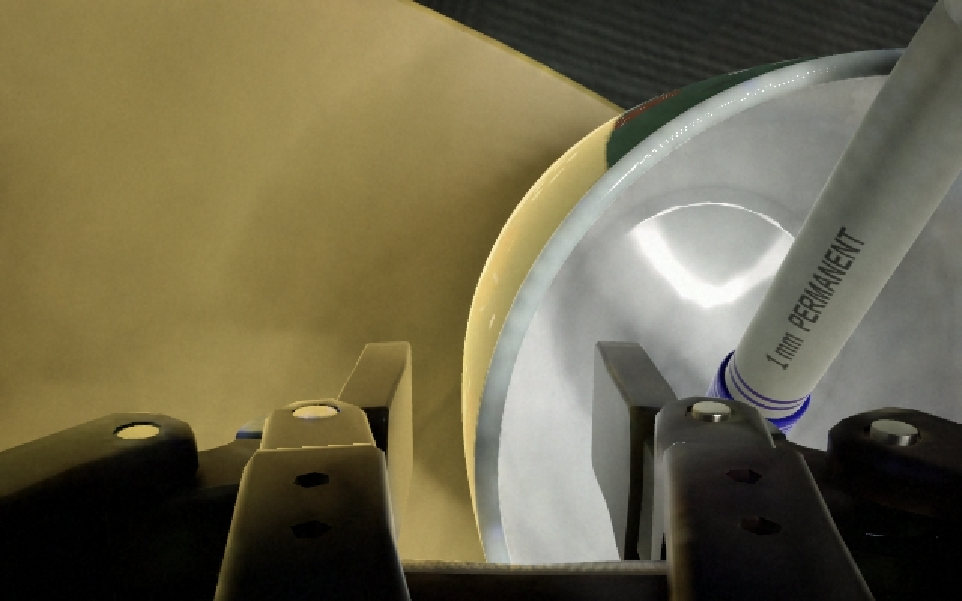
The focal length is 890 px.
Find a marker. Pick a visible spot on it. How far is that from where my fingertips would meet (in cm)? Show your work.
Where the fingertips would meet: at (504, 400), depth: about 14.8 cm
Marker: at (847, 235), depth: about 12.9 cm
Ahead = object depth - fingertip depth = 12.9 - 14.8 = -1.9 cm
Right of the fingertips: about 4.9 cm
Down from the fingertips: about -2.6 cm
Distance = sqrt(ahead^2 + right^2 + down^2) = sqrt((-1.9)^2 + 4.9^2 + (-2.6)^2) = 5.9 cm
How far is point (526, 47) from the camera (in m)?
0.907
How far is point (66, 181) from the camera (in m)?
0.202
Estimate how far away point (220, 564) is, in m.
0.095
